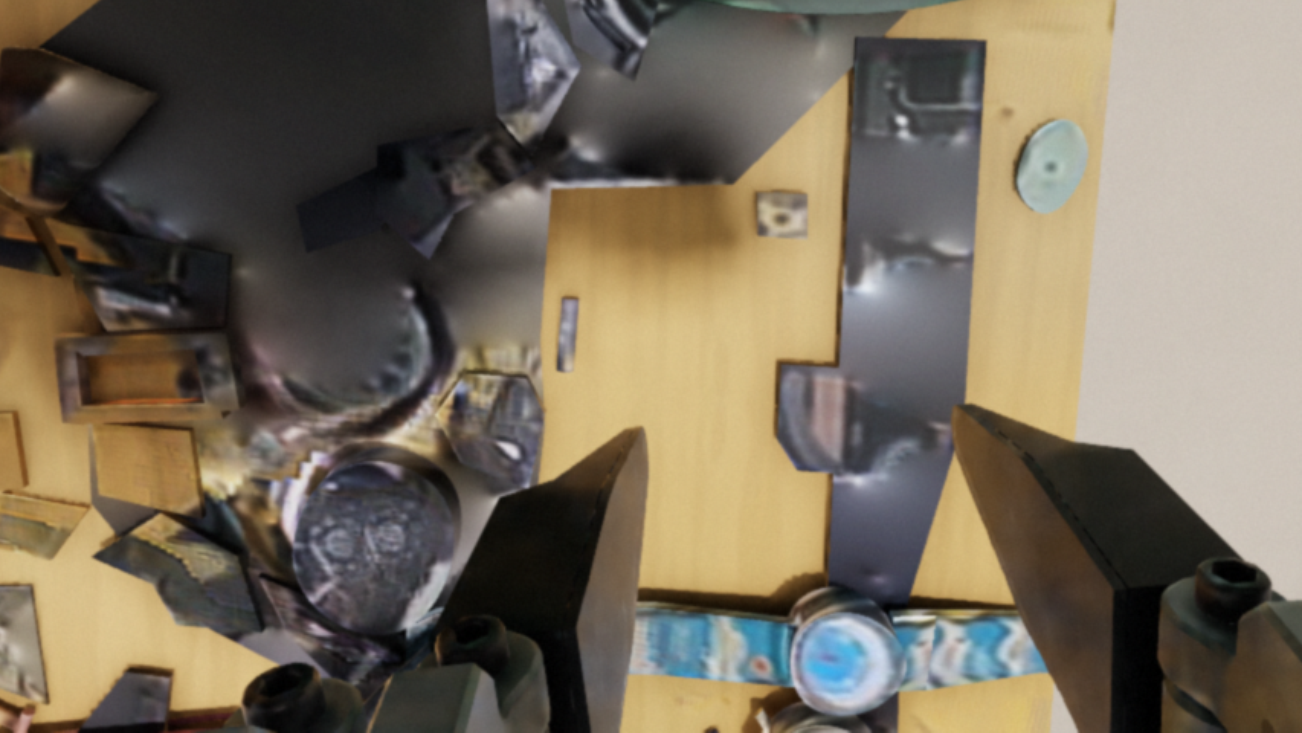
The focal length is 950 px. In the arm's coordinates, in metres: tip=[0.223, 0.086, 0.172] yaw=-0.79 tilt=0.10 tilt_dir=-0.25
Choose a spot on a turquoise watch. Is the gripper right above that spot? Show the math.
Turquoise watch: pixel (896, 652)
Going straight down, the gripper lands at: (742, 309)
Gap right in the image ≈ 0.029 m
Gap up in the image ≈ -0.083 m
Image right, in the arm's axes = (cos(yaw), sin(yaw)) = (cos(-0.79), sin(-0.79)) = (0.704, -0.710)
Image up, in the arm's axes = (-sin(yaw), cos(yaw)) = (0.710, 0.704)
Move = gap right × image right + gap up × image up = 0.029 × (0.704, -0.710) + (-0.083) × (0.710, 0.704) = (-0.039, -0.079) m
New position = tip + move = (0.223, 0.086) + (-0.039, -0.079) = (0.184, 0.007) m
Distance to move = √((-0.039)² + (-0.079)²) = 0.088 m
Lined up (within 0.02 m)? 0.088 ≥ 0.02, so no
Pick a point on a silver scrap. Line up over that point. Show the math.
Silver scrap: pixel (544, 83)
Going straight down, the gripper lands at: (742, 309)
Gap right in the image ≈ -0.040 m
Gap up in the image ≈ 0.055 m
Image right, in the arm's axes = (cos(yaw), sin(yaw)) = (cos(-0.79), sin(-0.79)) = (0.704, -0.710)
Image up, in the arm's axes = (-sin(yaw), cos(yaw)) = (0.710, 0.704)
Move = gap right × image right + gap up × image up = -0.040 × (0.704, -0.710) + 0.055 × (0.710, 0.704) = (0.011, 0.067) m
New position = tip + move = (0.223, 0.086) + (0.011, 0.067) = (0.234, 0.153) m
Distance to move = √(0.011² + 0.067²) = 0.068 m
Lined up to begin with (within 0.02 m)? 0.068 ≥ 0.02, so no
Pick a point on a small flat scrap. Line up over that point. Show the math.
Small flat scrap: pixel (28, 526)
Going straight down, the gripper lands at: (742, 309)
Gap right in the image ≈ -0.166 m
Gap up in the image ≈ -0.034 m
Image right, in the arm's axes = (cos(yaw), sin(yaw)) = (cos(-0.79), sin(-0.79)) = (0.704, -0.710)
Image up, in the arm's axes = (-sin(yaw), cos(yaw)) = (0.710, 0.704)
Move = gap right × image right + gap up × image up = -0.166 × (0.704, -0.710) + (-0.034) × (0.710, 0.704) = (-0.141, 0.094) m
New position = tip + move = (0.223, 0.086) + (-0.141, 0.094) = (0.082, 0.180) m
Distance to move = √((-0.141)² + 0.094²) = 0.169 m
Lined up to begin with (within 0.02 m)? 0.169 ≥ 0.02, so no
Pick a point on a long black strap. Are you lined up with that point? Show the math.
Long black strap: pixel (849, 432)
Going straight down, the gripper lands at: (742, 309)
Gap right in the image ≈ 0.023 m
Gap up in the image ≈ -0.032 m
Image right, in the arm's axes = (cos(yaw), sin(yaw)) = (cos(-0.79), sin(-0.79)) = (0.704, -0.710)
Image up, in the arm's axes = (-sin(yaw), cos(yaw)) = (0.710, 0.704)
Move = gap right × image right + gap up × image up = 0.023 × (0.704, -0.710) + (-0.032) × (0.710, 0.704) = (-0.007, -0.039) m
New position = tip + move = (0.223, 0.086) + (-0.007, -0.039) = (0.216, 0.047) m
Distance to move = √((-0.007)² + (-0.039)²) = 0.040 m
Lined up (within 0.02 m)? 0.040 ≥ 0.02, so no
